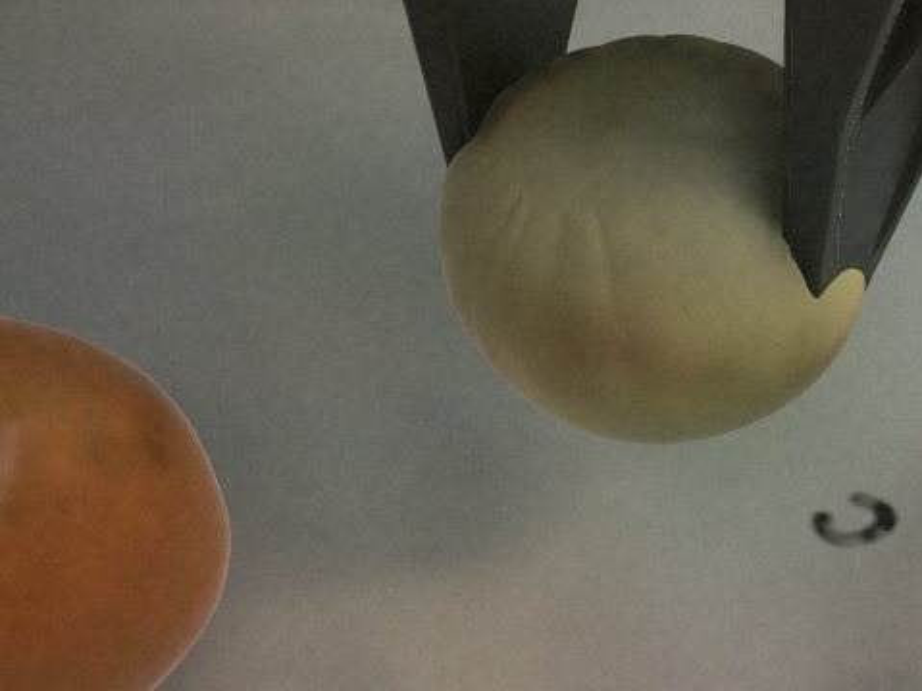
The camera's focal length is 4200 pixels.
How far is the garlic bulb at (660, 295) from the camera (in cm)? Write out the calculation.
Real span ≈ 4.9 cm
Edges: (566, 54), (715, 436)
Span in pixels = √((715 - 566)² + (436 - 54)²) = 410 px
Depth = focal length · real span / span in pixels = 4200 · 4.9 / 410 = 50.2 cm
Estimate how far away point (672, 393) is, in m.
0.491
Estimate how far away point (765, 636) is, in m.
0.552
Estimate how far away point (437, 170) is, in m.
0.623
